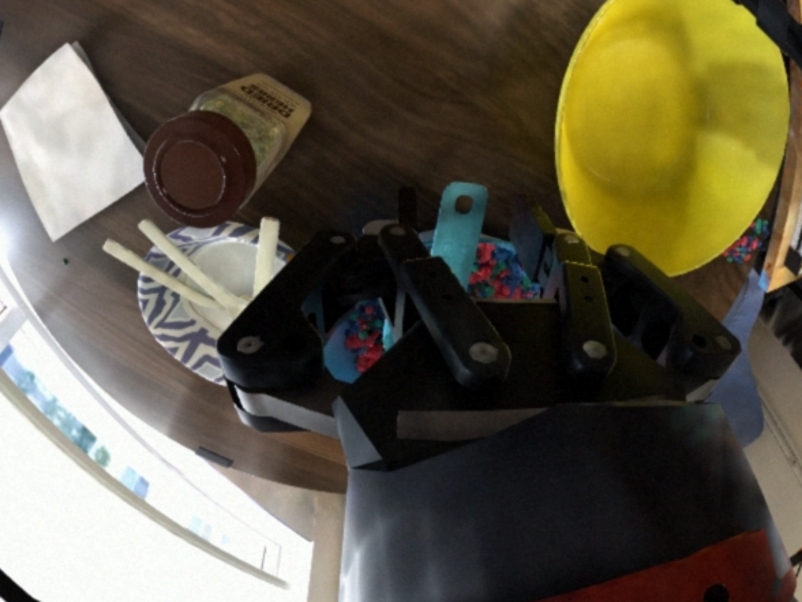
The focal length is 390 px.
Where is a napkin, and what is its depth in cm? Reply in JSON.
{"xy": [89, 138], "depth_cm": 21.7}
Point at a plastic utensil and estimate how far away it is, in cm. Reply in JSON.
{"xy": [187, 288], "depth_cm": 24.6}
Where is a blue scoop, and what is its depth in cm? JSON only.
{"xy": [453, 243], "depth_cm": 18.1}
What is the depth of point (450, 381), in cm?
7.6
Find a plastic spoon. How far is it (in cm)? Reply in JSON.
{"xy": [192, 270], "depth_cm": 23.5}
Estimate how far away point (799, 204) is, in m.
0.373
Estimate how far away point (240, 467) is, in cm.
45.0
